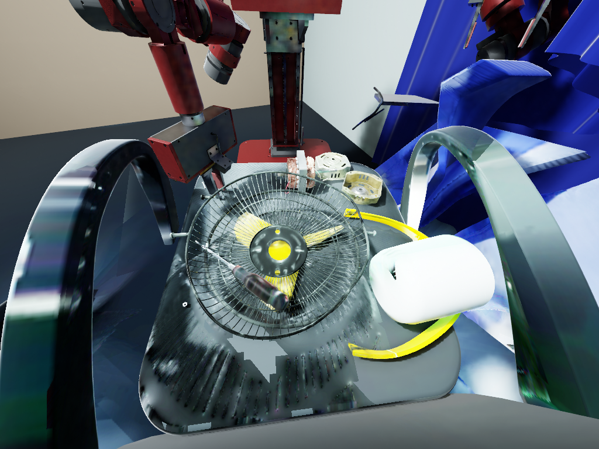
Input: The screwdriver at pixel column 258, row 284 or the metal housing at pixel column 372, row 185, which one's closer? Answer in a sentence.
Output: Of the metal housing at pixel column 372, row 185 and the screwdriver at pixel column 258, row 284, the shallower in depth is the screwdriver.
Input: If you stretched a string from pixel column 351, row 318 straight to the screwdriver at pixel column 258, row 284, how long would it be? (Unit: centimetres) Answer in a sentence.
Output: As the crow flies, pixel column 351, row 318 to the screwdriver at pixel column 258, row 284 is 15.5 centimeters.
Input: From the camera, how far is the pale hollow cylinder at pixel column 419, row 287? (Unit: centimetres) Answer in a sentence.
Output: From the viewpoint of this photo, the pale hollow cylinder at pixel column 419, row 287 is 24.7 centimeters away.
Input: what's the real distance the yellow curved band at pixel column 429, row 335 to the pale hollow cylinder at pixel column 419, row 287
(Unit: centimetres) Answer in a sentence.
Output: As the crow flies, the yellow curved band at pixel column 429, row 335 to the pale hollow cylinder at pixel column 419, row 287 is 9.9 centimeters.
